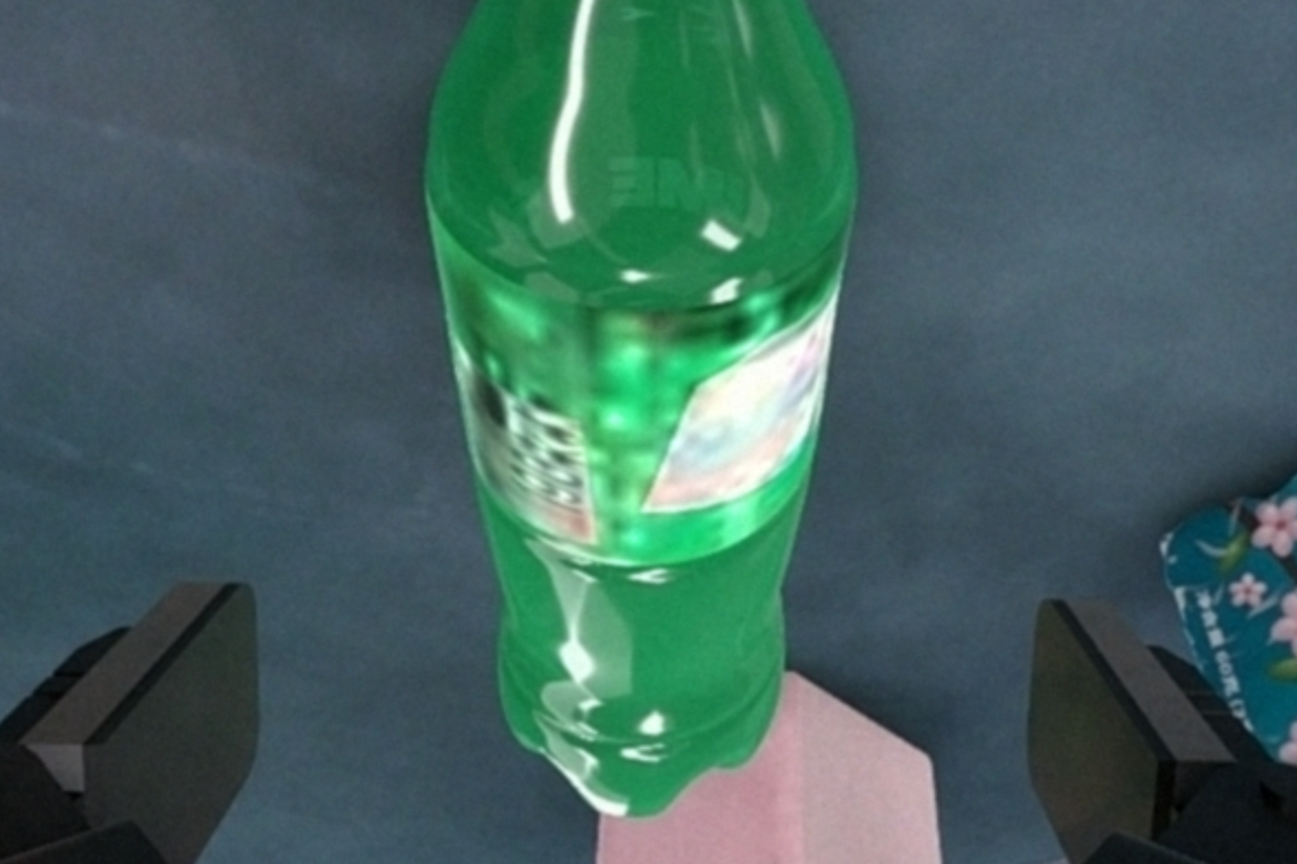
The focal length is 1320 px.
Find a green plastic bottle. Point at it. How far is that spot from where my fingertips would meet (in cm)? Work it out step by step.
Where the fingertips would meet: at (651, 649), depth ≈ 15.1 cm
Green plastic bottle: at (597, 100), depth ≈ 16.2 cm
Forward = object depth − fingertip depth = 16.2 − 15.1 = 1.1 cm
Right of the fingertips ≈ -0.7 cm
Down from the fingertips ≈ -6.5 cm
Total distance = √(forward² + right² + down²) = √(1.1² + (-0.7)² + (-6.5)²) = 6.6 cm
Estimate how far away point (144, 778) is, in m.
0.113
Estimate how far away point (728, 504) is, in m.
0.211
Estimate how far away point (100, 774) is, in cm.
10.5
